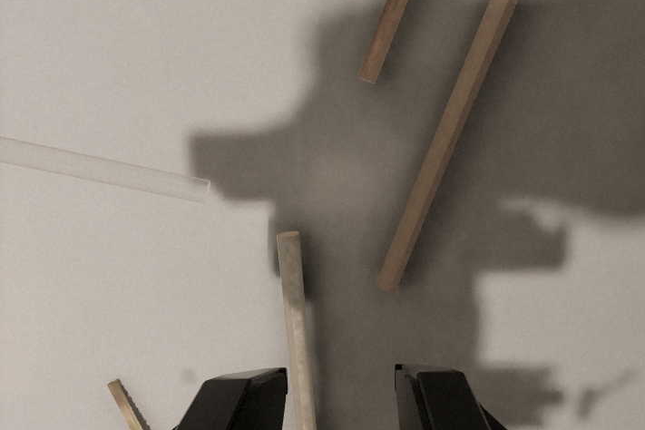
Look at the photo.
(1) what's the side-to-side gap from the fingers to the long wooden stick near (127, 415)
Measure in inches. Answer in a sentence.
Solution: Lining my fingers up with the long wooden stick near (127, 415) takes a sideways move of 2.6 inches to the left.
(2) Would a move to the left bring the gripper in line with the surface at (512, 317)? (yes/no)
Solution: No
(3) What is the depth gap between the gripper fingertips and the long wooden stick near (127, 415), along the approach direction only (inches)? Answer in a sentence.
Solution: The long wooden stick near (127, 415) lies ahead of the gripper tips, along the gripper axis, by 1.7 inches.
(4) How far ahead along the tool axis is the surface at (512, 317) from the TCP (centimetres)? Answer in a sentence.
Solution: The surface at (512, 317) lies ahead of the gripper tips, along the gripper axis, by 4.3 centimetres.
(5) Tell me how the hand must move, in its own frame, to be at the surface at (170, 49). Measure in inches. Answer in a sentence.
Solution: Go 1.8 inches to the left, 2.8 inches up and 1.5 inches forward.
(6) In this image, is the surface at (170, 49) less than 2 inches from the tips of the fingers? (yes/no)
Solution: No
